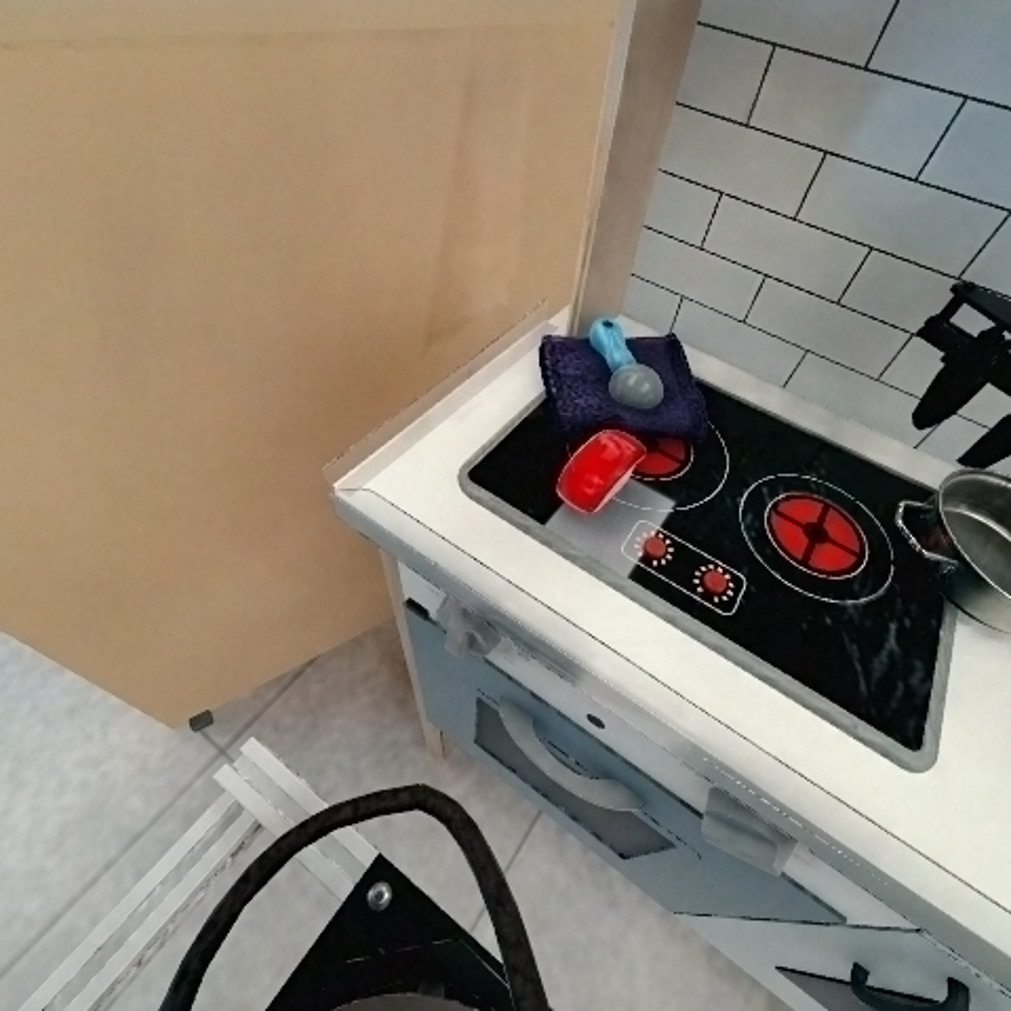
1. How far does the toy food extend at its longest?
2.2 inches.
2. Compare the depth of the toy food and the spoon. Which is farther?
The spoon.
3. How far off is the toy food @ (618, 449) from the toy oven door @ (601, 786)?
9.2 inches.
